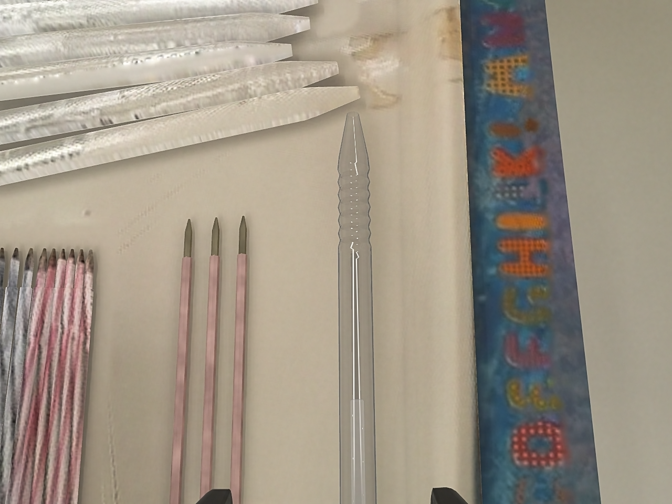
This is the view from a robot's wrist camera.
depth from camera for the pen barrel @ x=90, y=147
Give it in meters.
Around 0.23 m.
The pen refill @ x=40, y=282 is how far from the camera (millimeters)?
Around 225 mm.
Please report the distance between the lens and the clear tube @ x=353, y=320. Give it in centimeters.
Around 21 cm.
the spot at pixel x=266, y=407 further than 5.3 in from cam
Yep.
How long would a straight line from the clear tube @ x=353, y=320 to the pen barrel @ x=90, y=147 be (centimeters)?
Around 9 cm.
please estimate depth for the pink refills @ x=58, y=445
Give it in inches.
Around 8 in.
